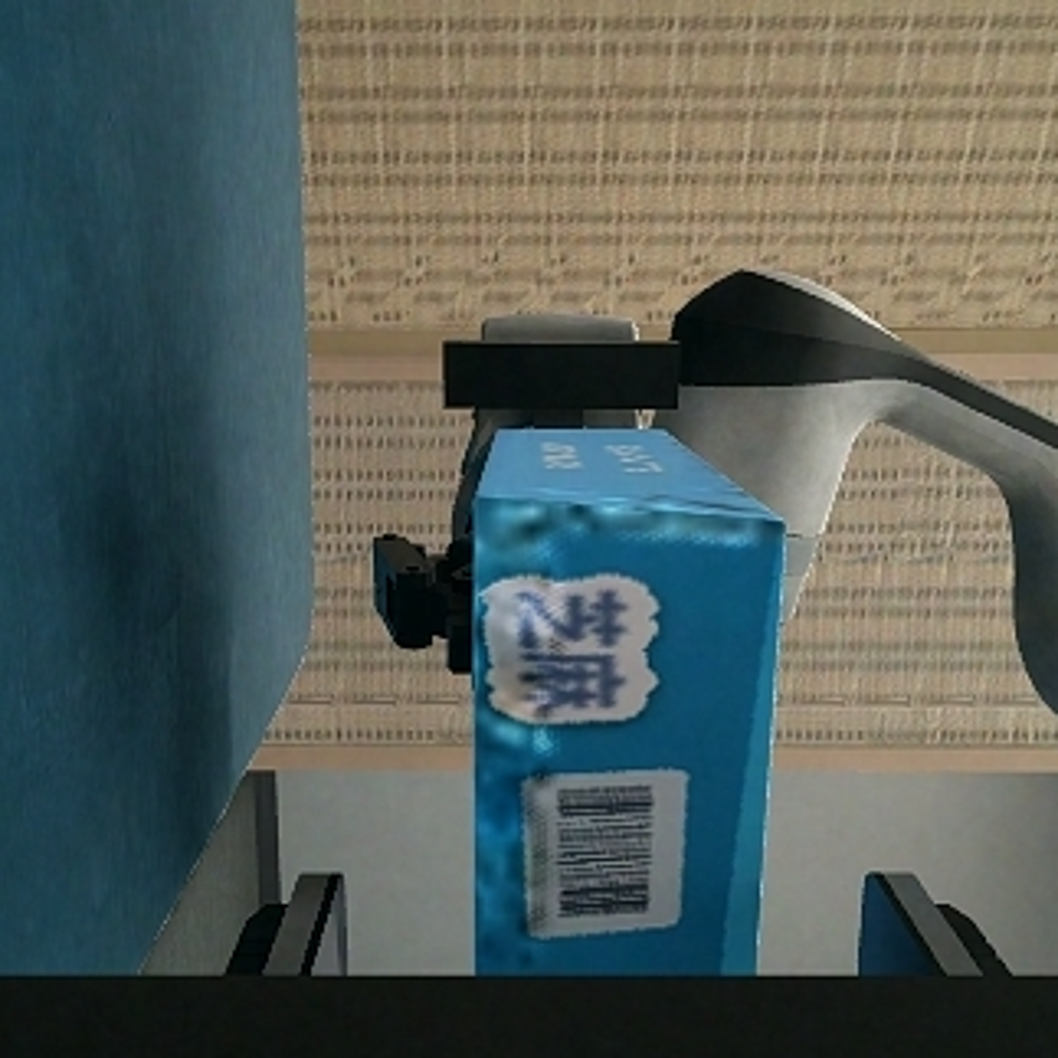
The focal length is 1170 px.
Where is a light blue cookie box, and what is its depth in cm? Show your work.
Location: (587, 791)
Edge pixels: (474, 702), (773, 702)
Span in pixels = 773 - 474 = 299 px
Real span ≈ 4.8 cm
Distance = focal length × real span / span in pixels = 1170 × 4.8 / 299 = 18.8 cm
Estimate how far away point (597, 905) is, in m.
0.198
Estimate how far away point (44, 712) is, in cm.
41.4
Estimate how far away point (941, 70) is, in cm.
118.8
